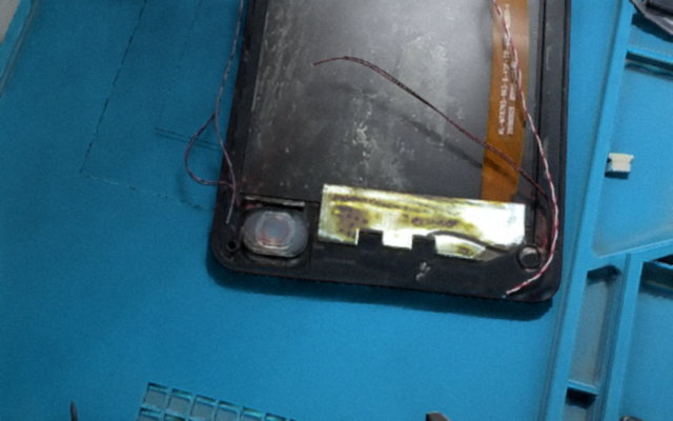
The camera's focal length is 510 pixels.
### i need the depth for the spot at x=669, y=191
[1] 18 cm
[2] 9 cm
1

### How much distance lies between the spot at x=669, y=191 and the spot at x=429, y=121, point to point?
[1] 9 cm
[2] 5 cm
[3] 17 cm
1

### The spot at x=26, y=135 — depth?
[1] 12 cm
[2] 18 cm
2

